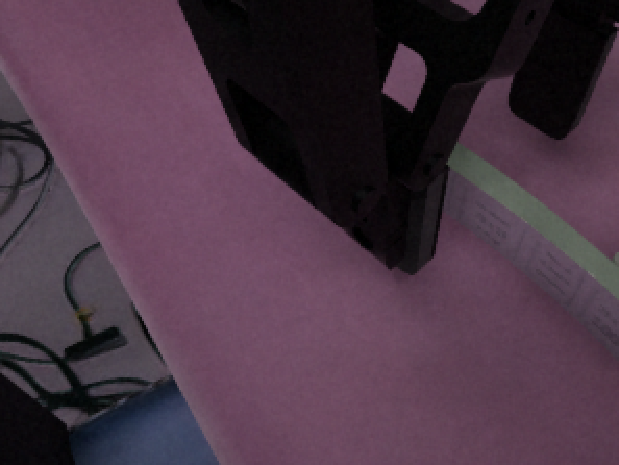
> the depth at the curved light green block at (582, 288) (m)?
0.137
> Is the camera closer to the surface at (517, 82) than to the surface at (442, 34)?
No
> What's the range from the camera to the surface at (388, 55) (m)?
0.109
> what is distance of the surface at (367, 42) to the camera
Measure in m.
0.069
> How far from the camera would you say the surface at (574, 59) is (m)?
0.144
